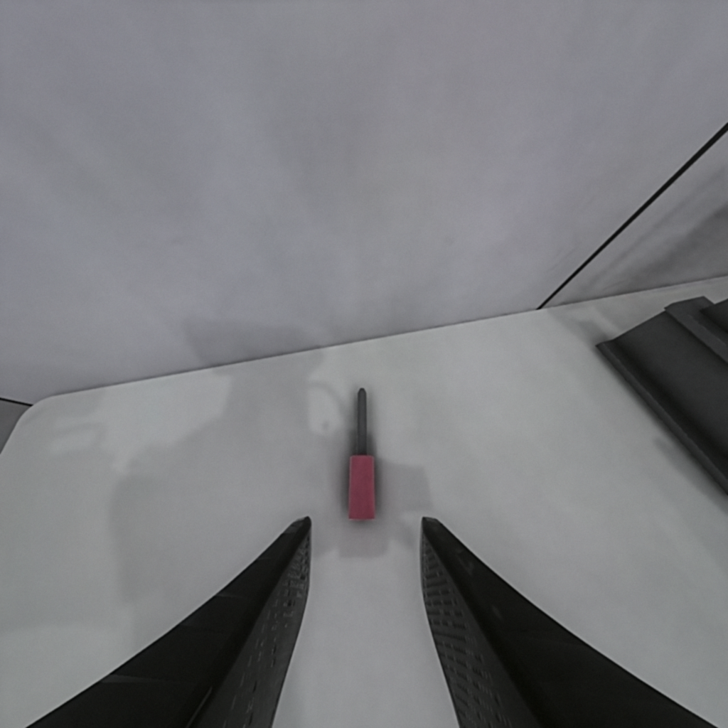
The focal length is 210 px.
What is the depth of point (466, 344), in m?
0.166
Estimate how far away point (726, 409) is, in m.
0.119
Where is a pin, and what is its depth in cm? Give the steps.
Position in the image: (357, 479)
Endpoints: (361, 387), (361, 519)
Span in pixels = 519 − 387 = 132 px
True span ≈ 7.1 cm
Distance from the camera = focal length × true span / span in pixels = 210 × 7.1 / 132 = 11.3 cm
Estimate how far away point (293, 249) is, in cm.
9.8
